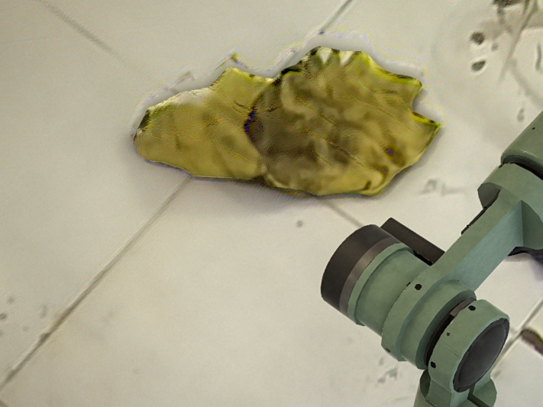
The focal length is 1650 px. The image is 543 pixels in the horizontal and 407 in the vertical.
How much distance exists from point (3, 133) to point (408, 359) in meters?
1.020

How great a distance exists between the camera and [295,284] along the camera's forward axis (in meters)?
1.804

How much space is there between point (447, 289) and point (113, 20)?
1.073 m

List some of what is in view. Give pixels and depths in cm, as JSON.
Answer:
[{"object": "yellow green rag", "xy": [325, 147], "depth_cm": 185.0}]

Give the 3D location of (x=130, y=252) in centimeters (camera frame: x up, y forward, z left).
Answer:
(-5.4, 182.5, 15.5)

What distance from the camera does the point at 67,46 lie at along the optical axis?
194.2 cm

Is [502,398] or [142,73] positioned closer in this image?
[502,398]

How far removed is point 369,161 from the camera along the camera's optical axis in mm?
1845

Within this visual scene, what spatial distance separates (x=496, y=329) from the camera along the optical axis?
3.119ft

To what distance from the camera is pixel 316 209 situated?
1843 mm

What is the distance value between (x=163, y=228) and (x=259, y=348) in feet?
0.584

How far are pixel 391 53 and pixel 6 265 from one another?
506 millimetres

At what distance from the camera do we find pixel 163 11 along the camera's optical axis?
1.960m

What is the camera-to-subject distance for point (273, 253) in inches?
71.68

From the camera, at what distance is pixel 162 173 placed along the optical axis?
1867 mm

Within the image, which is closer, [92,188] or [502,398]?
[502,398]

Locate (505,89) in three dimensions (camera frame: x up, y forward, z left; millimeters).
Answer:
(131, 1903, -270)
